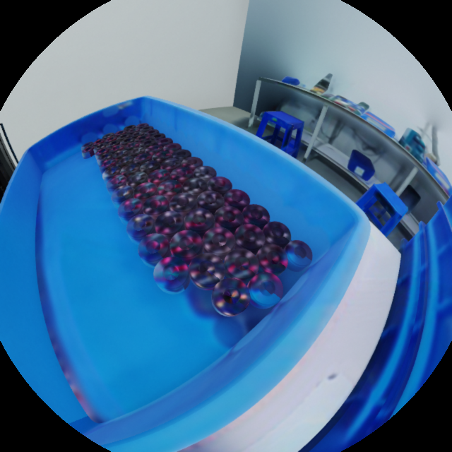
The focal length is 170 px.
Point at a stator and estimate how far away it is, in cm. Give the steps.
Position in the image: (253, 215)
Opposite edges: (242, 212), (269, 219)
Apparent span = √((269 − 242)² + (219 − 212)²) = 28 px
Actual span ≈ 3.4 cm
Depth = focal length × actual span ÷ apparent span = 170 × 3.4 ÷ 28 = 20.6 cm
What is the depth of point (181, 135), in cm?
28.9
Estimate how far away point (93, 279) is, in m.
0.148
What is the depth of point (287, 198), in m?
0.188
